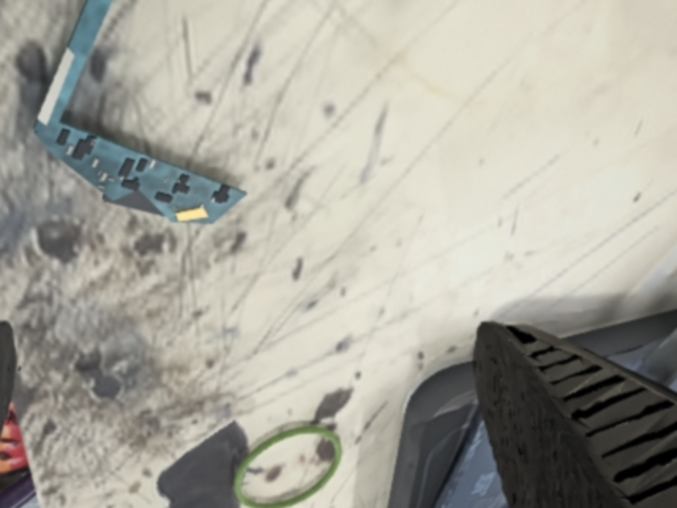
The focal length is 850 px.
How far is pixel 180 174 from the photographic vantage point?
136mm

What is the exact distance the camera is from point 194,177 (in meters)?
0.14

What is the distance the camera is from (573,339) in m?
0.22

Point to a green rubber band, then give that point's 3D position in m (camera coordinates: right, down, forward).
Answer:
[245, 463], at (-0.021, 0.046, 0.189)

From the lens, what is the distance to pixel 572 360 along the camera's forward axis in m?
0.11

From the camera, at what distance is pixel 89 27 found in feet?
0.38

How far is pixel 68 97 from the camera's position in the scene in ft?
0.39

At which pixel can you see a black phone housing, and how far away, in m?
[422,480], 0.211 m

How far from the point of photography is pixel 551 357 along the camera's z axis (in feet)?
0.35

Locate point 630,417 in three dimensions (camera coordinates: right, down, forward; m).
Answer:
(0.031, 0.018, 0.097)

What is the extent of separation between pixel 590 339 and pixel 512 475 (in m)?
0.12

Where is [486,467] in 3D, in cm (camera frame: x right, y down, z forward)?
(3.6, 5.2, 21.4)

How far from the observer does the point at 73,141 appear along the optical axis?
124 millimetres

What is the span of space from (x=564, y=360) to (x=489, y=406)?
0.01 meters

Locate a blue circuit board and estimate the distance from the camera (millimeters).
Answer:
(172, 199), 138 millimeters

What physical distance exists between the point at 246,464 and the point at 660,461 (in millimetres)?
114
